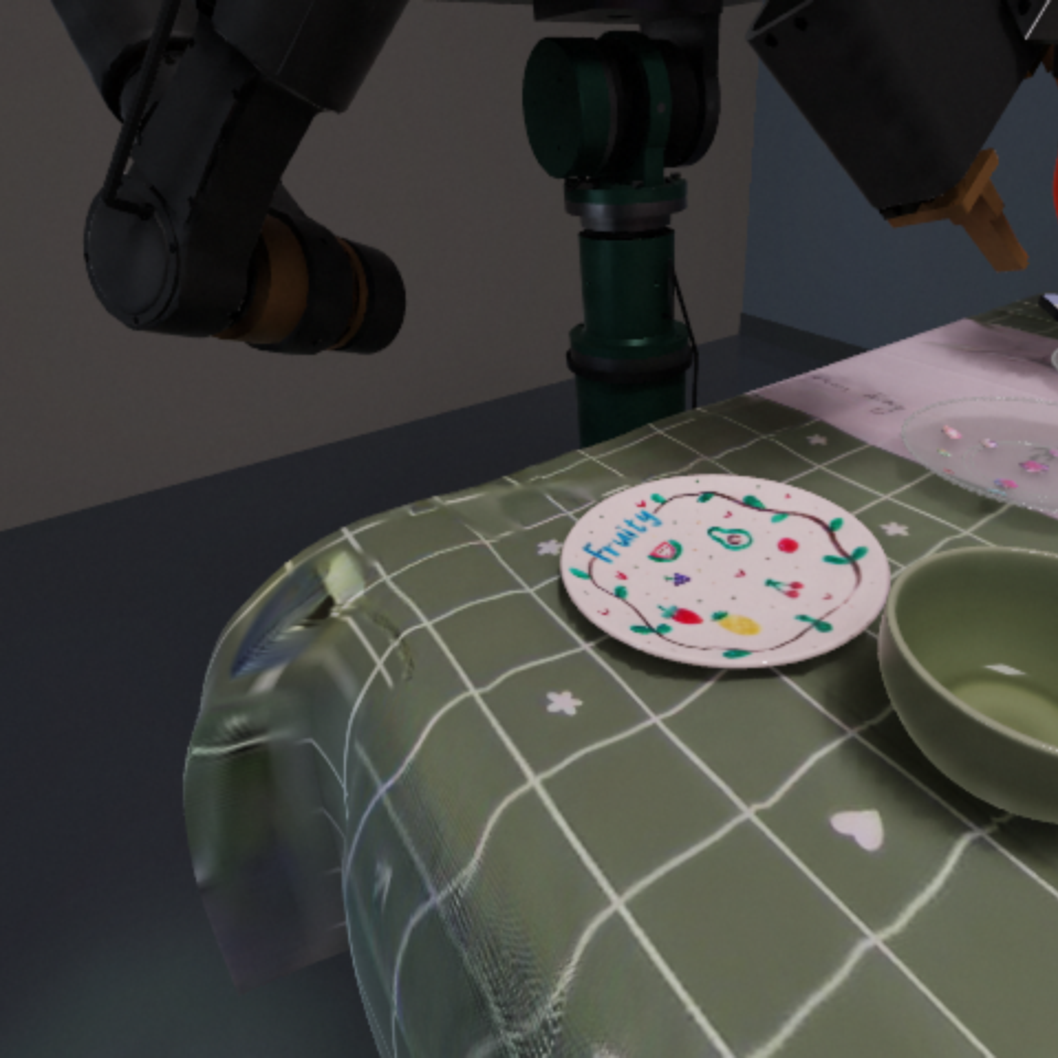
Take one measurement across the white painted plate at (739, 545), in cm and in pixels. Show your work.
True size ≈ 14.1 cm
Edges: (560, 570), (890, 570)
Size in the image = 890 - 560 = 330 px
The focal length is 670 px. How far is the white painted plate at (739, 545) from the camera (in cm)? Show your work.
Depth = focal length × true size / size in the image = 670 × 14.1 / 330 = 28.6 cm
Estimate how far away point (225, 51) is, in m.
0.254
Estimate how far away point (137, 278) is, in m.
0.288
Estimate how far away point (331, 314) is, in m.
0.358
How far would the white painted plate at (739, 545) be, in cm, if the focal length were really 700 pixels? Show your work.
Depth = focal length × true size / size in the image = 700 × 14.1 / 330 = 29.9 cm
